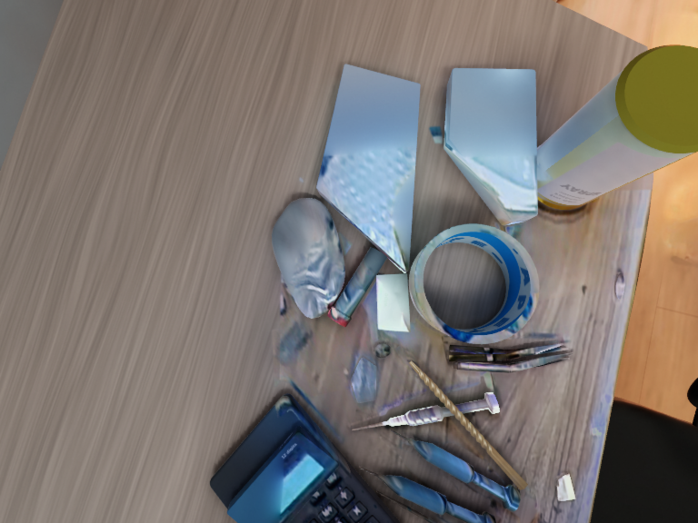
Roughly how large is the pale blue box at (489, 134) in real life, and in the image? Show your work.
Real span ≈ 12.7 cm
Opposite edges: (489, 69), (491, 211)
Span in the image = sqrt((491 - 489)^2 + (211 - 69)^2) = 142 px
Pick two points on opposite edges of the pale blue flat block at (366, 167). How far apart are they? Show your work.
Real span ≈ 8.4 cm
Opposite edges: (321, 165), (415, 170)
Span in the image = sqrt((415 - 321)^2 + (170 - 165)^2) = 94 px
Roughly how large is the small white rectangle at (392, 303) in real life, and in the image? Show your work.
Real span ≈ 5.1 cm
Opposite edges: (391, 274), (394, 331)
Span in the image = sqrt((394 - 391)^2 + (331 - 274)^2) = 57 px
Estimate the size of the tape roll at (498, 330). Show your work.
Real span ≈ 9.2 cm
Opposite edges: (430, 240), (520, 329)
Span in the image = sqrt((520 - 430)^2 + (329 - 240)^2) = 127 px
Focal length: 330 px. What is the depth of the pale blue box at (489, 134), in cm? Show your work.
Distance = focal length * real span / span in the image = 330 * 12.7 / 142 = 29.5 cm
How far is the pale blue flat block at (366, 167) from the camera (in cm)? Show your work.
Distance = focal length * real span / span in the image = 330 * 8.4 / 94 = 29.5 cm
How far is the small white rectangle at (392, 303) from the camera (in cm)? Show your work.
Distance = focal length * real span / span in the image = 330 * 5.1 / 57 = 29.5 cm
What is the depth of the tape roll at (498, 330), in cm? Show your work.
Distance = focal length * real span / span in the image = 330 * 9.2 / 127 = 23.9 cm
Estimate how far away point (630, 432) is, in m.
0.508
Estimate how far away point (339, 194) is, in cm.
29.4
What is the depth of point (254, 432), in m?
0.285
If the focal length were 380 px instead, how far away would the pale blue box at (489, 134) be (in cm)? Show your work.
Distance = focal length * real span / span in the image = 380 * 12.7 / 142 = 34.0 cm
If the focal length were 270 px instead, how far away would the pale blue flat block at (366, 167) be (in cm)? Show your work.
Distance = focal length * real span / span in the image = 270 * 8.4 / 94 = 24.1 cm
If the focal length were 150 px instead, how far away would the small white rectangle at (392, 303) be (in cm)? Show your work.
Distance = focal length * real span / span in the image = 150 * 5.1 / 57 = 13.4 cm
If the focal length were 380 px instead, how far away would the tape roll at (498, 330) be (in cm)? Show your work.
Distance = focal length * real span / span in the image = 380 * 9.2 / 127 = 27.5 cm
